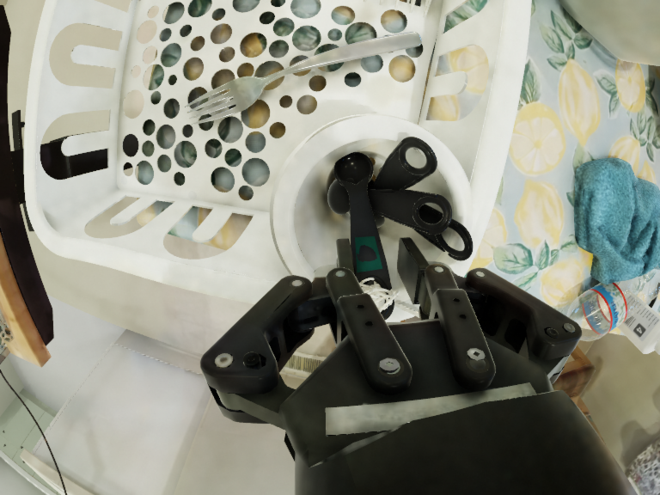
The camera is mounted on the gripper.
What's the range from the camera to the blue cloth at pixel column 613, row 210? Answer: 21.6 centimetres
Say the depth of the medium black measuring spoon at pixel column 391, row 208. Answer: 19.1 centimetres
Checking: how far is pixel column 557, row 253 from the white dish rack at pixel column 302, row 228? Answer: 30.3 centimetres
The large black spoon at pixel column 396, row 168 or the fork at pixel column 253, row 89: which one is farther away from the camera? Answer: the fork
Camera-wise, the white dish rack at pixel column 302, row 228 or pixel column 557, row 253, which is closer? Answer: the white dish rack at pixel column 302, row 228
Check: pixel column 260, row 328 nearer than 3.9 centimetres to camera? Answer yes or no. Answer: no
